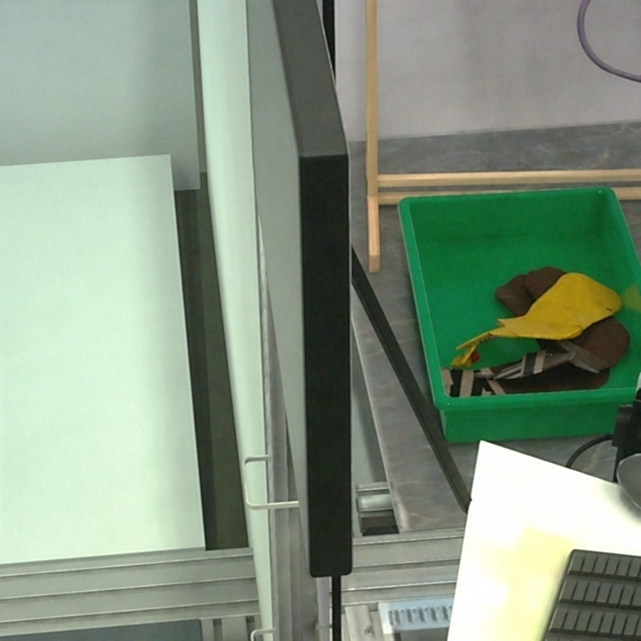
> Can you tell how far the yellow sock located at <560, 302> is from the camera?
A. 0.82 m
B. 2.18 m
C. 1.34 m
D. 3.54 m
B
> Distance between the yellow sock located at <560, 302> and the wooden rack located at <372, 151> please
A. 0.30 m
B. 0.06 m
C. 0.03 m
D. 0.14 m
A
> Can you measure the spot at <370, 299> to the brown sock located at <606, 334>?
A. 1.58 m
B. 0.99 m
B
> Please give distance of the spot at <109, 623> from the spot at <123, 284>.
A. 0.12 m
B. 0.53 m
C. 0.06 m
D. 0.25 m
B
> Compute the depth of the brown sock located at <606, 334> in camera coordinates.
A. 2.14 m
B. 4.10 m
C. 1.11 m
A
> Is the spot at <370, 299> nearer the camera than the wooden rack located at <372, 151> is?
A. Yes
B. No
A
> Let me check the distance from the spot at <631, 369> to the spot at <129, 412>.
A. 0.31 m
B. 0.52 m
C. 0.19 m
B
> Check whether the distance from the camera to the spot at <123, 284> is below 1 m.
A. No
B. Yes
A
